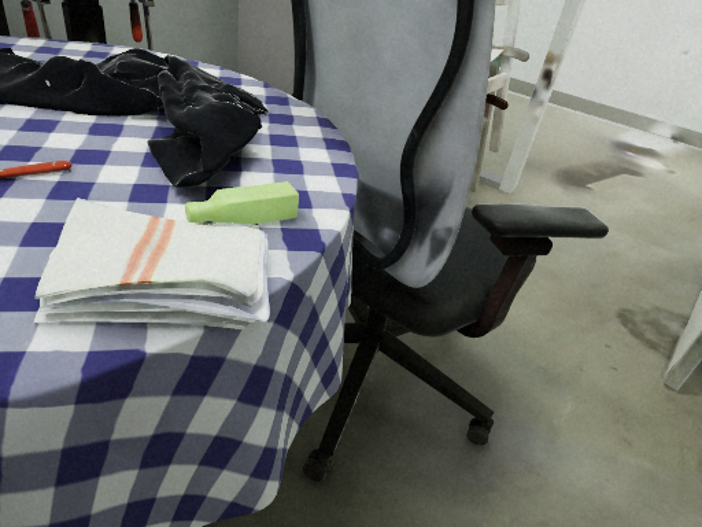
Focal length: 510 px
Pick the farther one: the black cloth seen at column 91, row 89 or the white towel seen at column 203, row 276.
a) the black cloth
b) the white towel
a
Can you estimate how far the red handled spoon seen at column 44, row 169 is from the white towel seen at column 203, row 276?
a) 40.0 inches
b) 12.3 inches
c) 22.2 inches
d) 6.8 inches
b
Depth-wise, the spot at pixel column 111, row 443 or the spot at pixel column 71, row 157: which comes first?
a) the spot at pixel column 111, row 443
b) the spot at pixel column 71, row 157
a
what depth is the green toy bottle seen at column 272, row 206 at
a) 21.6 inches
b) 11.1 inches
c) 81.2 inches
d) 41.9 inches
a
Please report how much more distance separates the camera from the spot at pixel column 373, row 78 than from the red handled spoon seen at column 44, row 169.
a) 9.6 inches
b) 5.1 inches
a
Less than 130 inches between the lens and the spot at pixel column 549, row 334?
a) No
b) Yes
b
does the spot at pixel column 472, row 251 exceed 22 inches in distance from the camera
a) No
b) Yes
b
